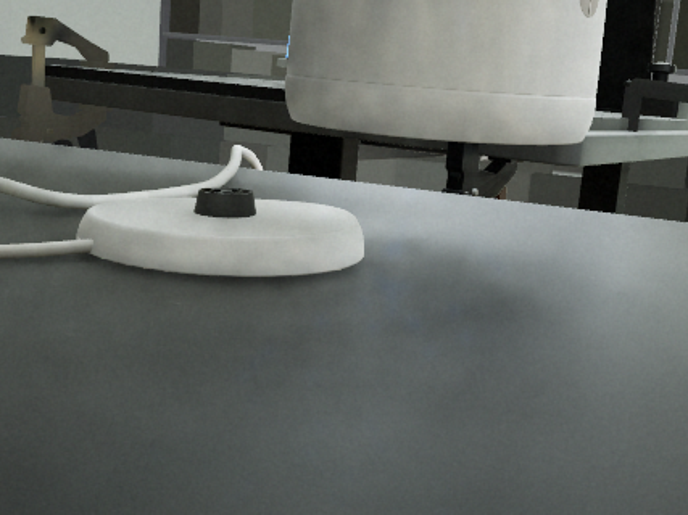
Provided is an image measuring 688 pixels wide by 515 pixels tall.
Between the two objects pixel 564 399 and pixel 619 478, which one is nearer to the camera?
pixel 619 478

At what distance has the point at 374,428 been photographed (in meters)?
0.243

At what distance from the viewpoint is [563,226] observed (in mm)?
616

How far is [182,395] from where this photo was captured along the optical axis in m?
0.258

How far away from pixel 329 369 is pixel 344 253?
14.4 centimetres

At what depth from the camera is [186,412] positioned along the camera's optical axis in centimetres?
24.5

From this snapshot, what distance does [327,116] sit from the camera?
369mm

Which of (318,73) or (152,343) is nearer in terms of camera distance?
(152,343)

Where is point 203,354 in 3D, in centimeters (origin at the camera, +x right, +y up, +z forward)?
(-4.3, -3.0, 29.4)

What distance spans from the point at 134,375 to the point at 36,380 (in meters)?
0.026

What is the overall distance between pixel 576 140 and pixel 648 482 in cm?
19.1

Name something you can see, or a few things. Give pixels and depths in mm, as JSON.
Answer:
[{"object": "extension cord cable", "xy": [221, 177], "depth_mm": 656}]

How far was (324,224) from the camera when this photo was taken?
1.444 ft

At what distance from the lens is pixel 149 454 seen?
218 millimetres

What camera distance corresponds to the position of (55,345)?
11.52 inches

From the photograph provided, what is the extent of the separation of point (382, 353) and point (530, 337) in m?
0.064

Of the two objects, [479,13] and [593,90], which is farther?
[593,90]

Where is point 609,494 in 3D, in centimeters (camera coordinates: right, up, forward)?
(6.0, -5.4, 21.3)
